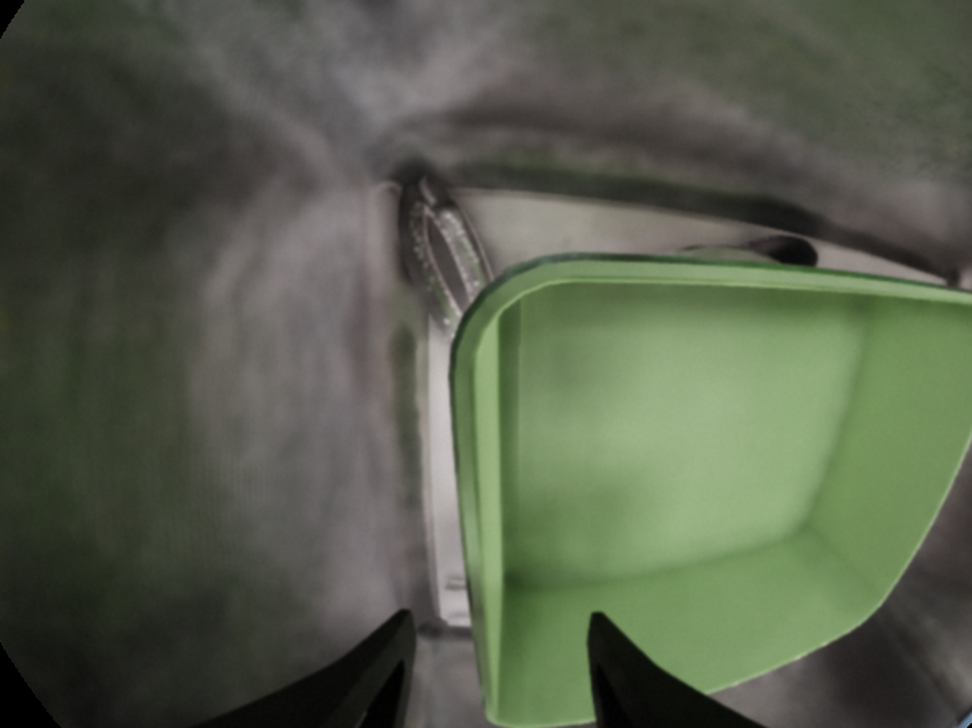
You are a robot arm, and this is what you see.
Should the gripper go up or down in the onboard camera view so it's aimed squarely at the green plastic tub at (x=836, y=410)?
Answer: It's up.
What's the remaining forward stroke to the green plastic tub at (x=836, y=410)?
Answer: Looks like 13.2 cm.
Gripper needs to face the surface at (x=686, y=675). What's the shift across and up/down?
Answer: Shift it 10.1 cm right and 11.8 cm down.
Does the green plastic tub at (x=836, y=410) lie left or right of the jaws?
Answer: Easy: right.
Determine whether the surface at (x=550, y=233) is positioned to the right of the gripper in the frame. (yes/no)
Answer: yes
